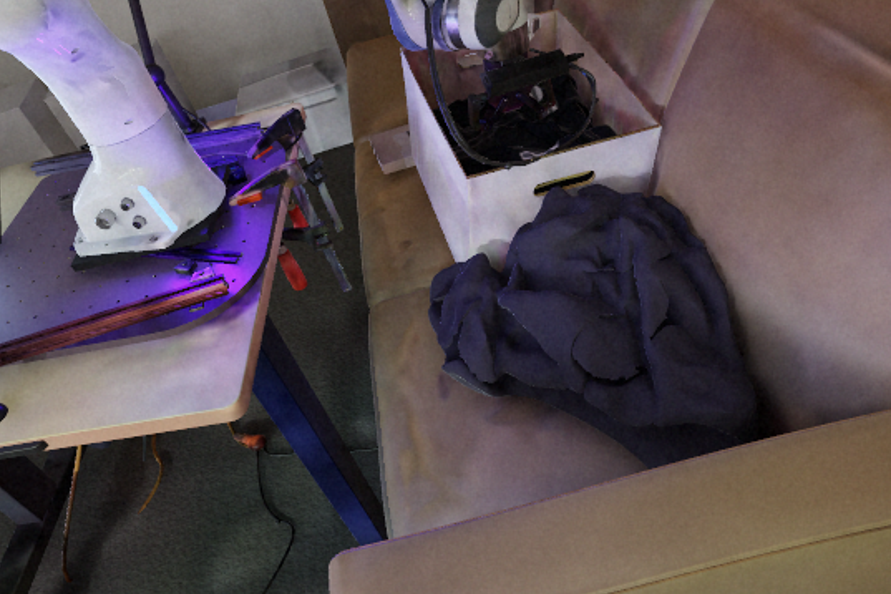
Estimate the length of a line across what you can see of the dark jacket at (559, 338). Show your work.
True size ≈ 39.4 cm
Endpoints: (443, 370), (728, 294)
Size in pixels = √((728 − 443)² + (370 − 294)²) = 295 px
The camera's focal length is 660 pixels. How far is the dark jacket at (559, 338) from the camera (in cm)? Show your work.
Distance = focal length × true size / size in pixels = 660 × 39.4 / 295 = 88.1 cm
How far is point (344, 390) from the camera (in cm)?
167.3
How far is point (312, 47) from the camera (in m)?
2.757
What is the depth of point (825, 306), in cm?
68.9
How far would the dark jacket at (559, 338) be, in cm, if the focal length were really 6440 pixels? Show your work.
Distance = focal length × true size / size in pixels = 6440 × 39.4 / 295 = 860.1 cm
